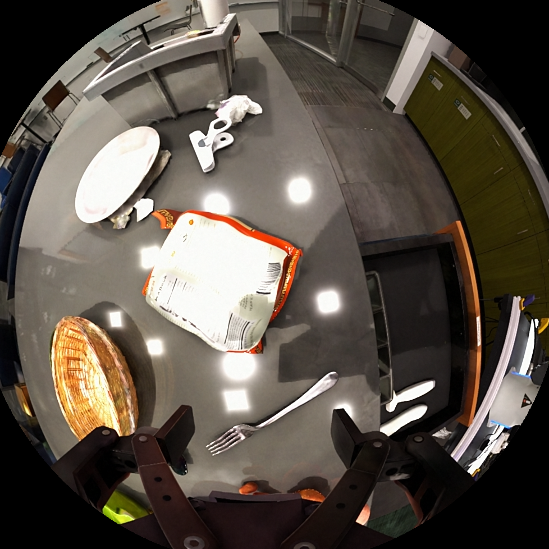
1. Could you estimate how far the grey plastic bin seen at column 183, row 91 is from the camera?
0.234 m
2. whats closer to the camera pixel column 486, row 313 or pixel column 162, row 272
Pixel column 162, row 272
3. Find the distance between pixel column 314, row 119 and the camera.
1.371 m
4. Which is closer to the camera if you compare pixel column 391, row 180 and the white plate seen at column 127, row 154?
The white plate seen at column 127, row 154
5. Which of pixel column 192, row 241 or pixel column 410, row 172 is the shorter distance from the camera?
Pixel column 192, row 241
